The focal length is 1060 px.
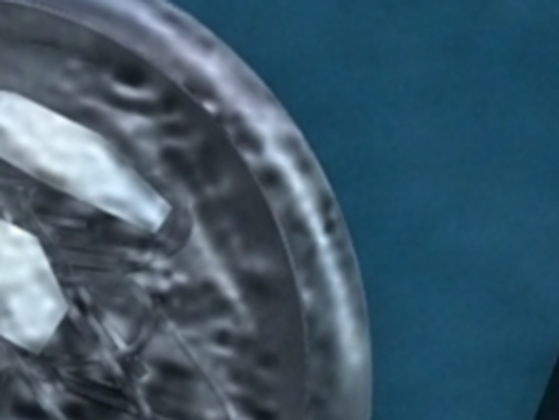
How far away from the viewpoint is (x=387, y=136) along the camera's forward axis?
0.120 meters

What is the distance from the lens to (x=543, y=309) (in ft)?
0.401

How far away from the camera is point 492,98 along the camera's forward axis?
0.123 meters

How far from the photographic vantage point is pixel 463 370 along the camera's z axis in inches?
4.72

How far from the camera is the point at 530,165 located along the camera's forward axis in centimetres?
12.3

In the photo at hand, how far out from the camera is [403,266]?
11.9 cm

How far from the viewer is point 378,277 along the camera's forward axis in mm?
119
